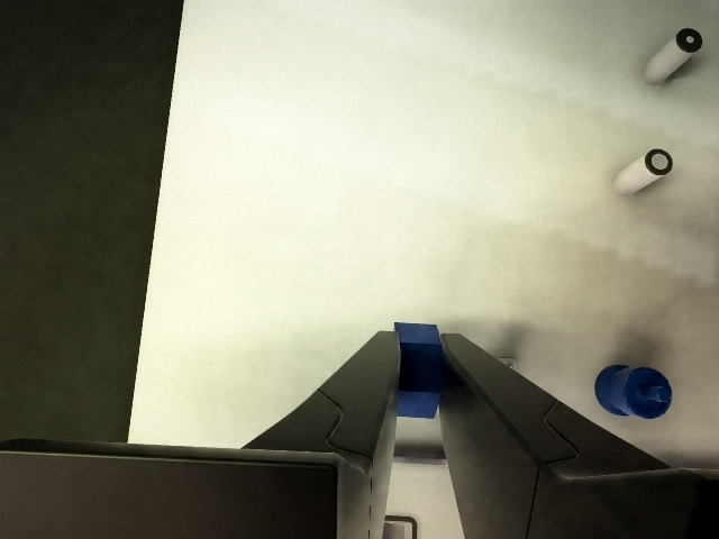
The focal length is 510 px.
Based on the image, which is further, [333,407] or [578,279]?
[578,279]

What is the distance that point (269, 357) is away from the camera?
0.148 meters

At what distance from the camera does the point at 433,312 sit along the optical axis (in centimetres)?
15.1

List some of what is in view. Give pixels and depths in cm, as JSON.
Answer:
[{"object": "small blue plug", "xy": [634, 391], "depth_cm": 13.6}]

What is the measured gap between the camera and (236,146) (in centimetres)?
15.9

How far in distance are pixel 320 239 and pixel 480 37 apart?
0.085 metres

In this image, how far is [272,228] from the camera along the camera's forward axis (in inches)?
6.07

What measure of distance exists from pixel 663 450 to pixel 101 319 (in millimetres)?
168

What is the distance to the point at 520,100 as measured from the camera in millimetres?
164

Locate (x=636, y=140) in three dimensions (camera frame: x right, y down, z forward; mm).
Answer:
(87, -41, 163)

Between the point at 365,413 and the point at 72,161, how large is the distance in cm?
14.3

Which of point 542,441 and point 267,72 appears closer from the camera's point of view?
point 542,441

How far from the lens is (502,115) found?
0.163 metres

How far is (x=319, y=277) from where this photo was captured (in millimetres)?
152

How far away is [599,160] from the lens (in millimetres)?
161

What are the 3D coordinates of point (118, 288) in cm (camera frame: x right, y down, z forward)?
(-7.3, 0.6, 15.6)

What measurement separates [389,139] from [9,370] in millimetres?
132

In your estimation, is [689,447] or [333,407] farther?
[689,447]
